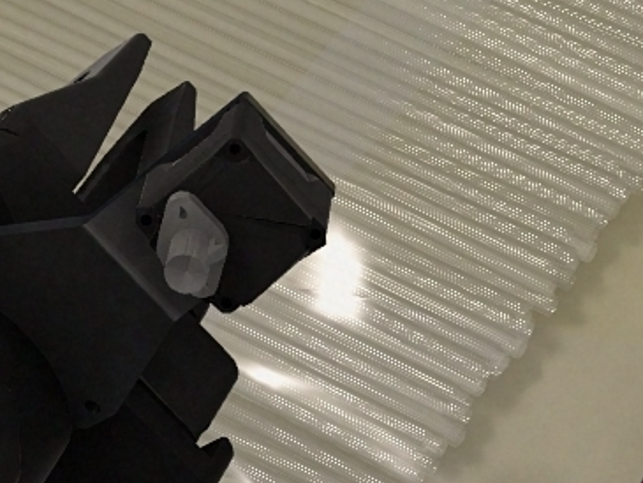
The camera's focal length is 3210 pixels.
Is the surface at (81, 478) more distant from the camera than 400 mm? Yes or no?
Yes
Checking: how far is the surface at (198, 214) from my camera right now? Reply in plain English.
Roughly 556 mm from the viewpoint.
The surface at (4, 148) is how far from the camera? Reply in plain English.
The surface at (4, 148) sits about 617 mm away.
depth of the surface at (254, 120)
Reply in plain English.
Roughly 567 mm.
